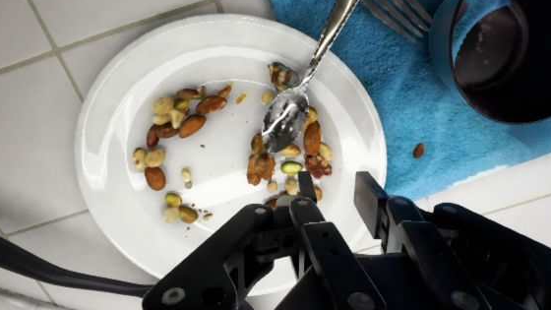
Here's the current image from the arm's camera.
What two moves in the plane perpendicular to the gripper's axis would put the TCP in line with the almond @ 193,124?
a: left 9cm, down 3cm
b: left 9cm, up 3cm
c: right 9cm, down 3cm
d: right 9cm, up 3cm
b: left 9cm, up 3cm
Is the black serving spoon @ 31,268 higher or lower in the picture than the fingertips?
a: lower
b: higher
a: lower
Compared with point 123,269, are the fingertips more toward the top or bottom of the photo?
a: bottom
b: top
b: top
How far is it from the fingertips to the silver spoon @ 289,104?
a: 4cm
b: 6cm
b: 6cm
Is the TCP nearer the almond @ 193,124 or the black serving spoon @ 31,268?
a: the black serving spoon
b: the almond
b: the almond
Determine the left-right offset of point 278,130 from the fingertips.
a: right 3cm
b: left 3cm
b: left 3cm
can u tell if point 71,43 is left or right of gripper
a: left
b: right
a: left
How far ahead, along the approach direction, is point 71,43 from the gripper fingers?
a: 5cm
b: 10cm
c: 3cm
a: 5cm
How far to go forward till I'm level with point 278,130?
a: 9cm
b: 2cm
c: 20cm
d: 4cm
d: 4cm
